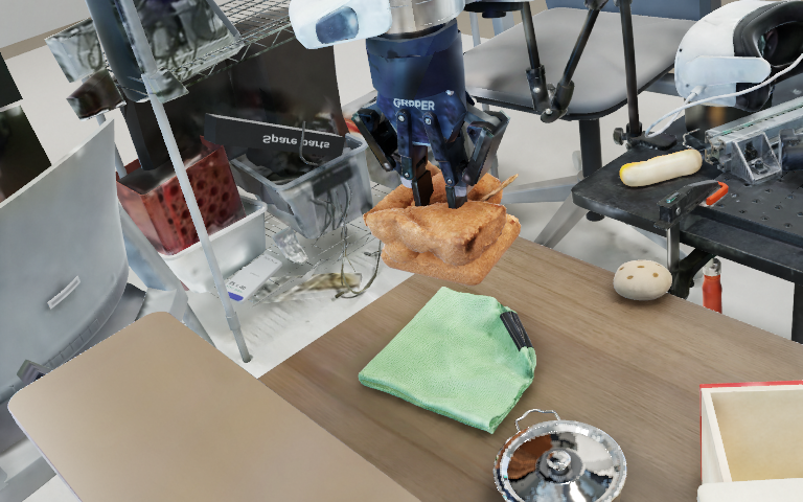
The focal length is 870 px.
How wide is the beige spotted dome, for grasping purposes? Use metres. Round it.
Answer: 0.05
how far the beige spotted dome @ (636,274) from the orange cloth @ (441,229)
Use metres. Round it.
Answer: 0.24
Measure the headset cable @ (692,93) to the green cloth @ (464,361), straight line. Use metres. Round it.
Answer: 0.43
